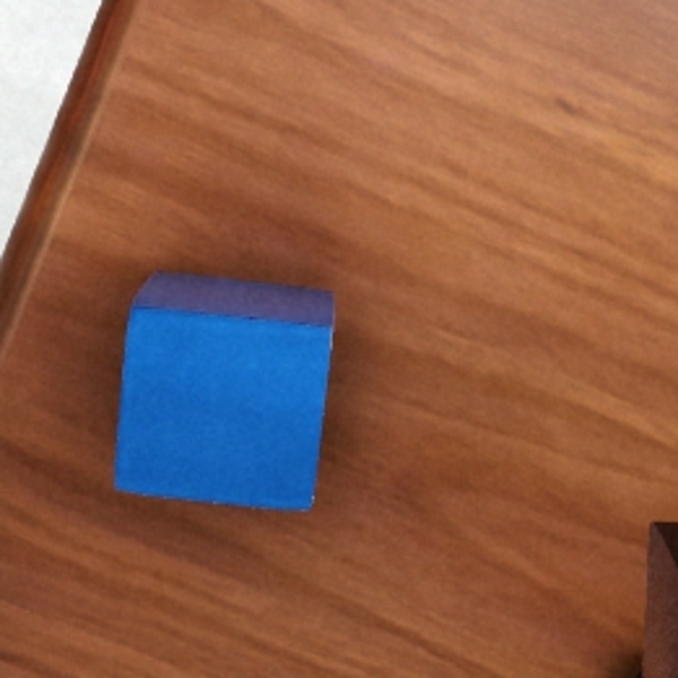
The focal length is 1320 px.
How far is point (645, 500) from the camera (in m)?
0.229
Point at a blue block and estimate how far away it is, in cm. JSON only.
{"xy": [245, 411], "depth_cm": 19.4}
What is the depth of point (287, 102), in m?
0.215
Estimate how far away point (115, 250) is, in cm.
21.9
